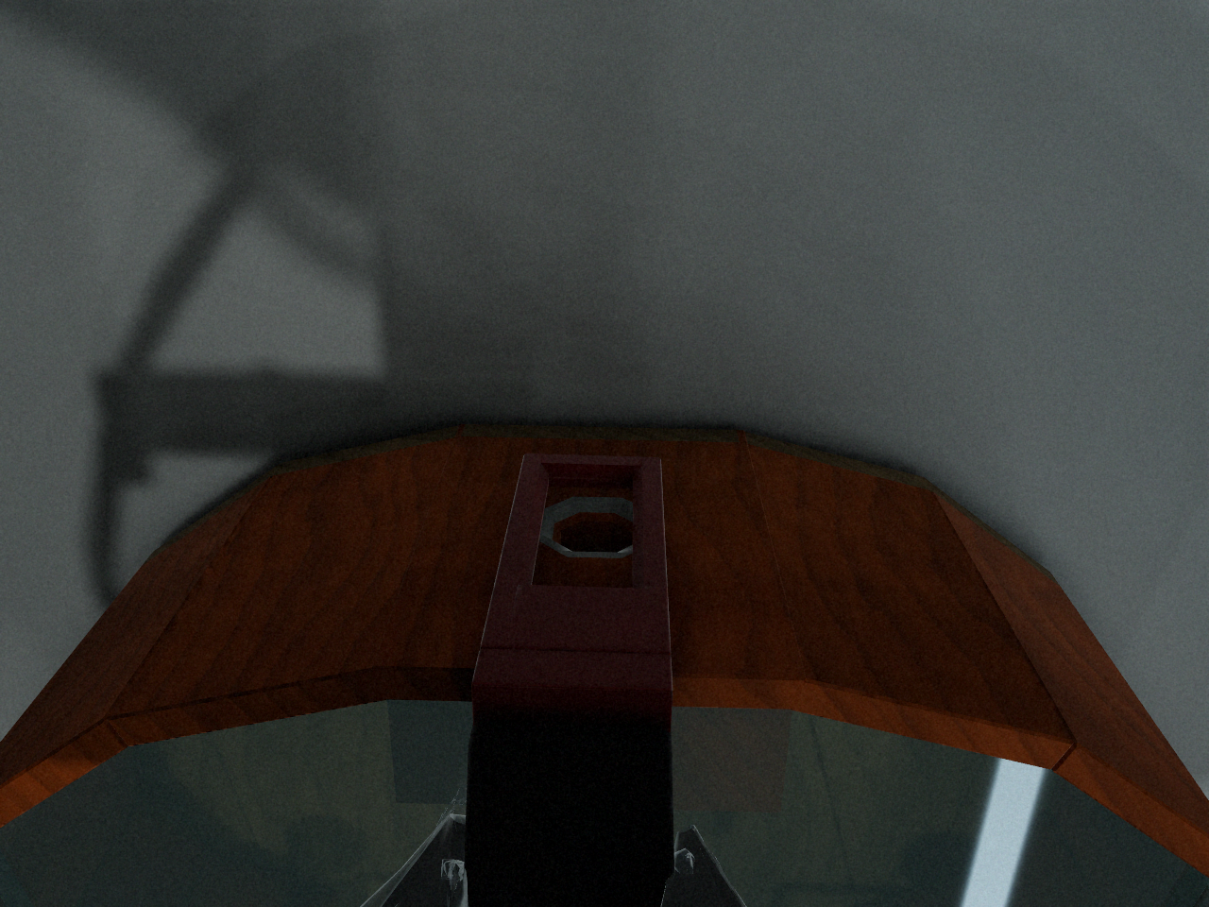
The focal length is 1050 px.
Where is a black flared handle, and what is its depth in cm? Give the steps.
Pixel: (574, 799)
Edges: (472, 680), (672, 680)
Size in pixels = 672 − 472 = 200 px
True size ≈ 1.6 cm
Depth = focal length × true size / size in pixels = 1050 × 1.6 / 200 = 8.4 cm
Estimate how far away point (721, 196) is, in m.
0.142
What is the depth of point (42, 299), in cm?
15.0
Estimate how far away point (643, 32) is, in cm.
13.4
